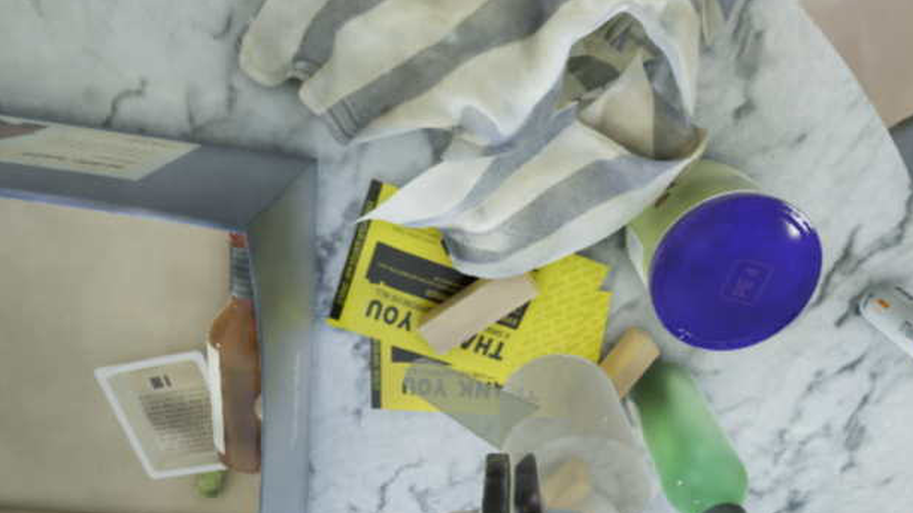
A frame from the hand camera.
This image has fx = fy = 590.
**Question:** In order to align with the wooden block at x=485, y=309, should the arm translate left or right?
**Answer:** left

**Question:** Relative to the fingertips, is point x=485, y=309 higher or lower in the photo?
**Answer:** higher

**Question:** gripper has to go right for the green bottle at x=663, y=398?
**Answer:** yes

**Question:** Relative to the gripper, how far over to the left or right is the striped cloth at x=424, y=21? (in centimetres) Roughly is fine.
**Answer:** left: 4

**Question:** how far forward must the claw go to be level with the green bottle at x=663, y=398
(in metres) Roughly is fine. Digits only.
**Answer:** 0.18

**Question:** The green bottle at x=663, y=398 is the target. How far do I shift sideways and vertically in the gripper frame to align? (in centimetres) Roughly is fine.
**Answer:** right: 10, then down: 5

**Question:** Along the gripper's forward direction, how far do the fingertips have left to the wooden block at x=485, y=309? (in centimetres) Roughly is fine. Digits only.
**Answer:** 18

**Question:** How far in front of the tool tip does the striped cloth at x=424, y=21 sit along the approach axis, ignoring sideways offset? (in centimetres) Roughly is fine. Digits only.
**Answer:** 11

